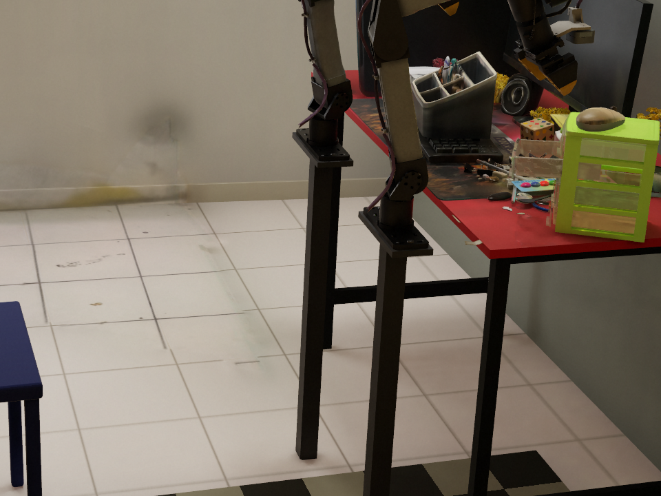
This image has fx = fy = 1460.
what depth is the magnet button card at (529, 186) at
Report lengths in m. 2.99 m
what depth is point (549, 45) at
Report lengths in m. 2.62 m
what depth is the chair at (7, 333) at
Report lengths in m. 3.01 m
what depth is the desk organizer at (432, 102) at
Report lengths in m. 3.18 m
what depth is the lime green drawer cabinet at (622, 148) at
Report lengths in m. 2.73 m
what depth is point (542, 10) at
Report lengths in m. 2.61 m
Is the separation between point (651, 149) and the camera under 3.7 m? yes
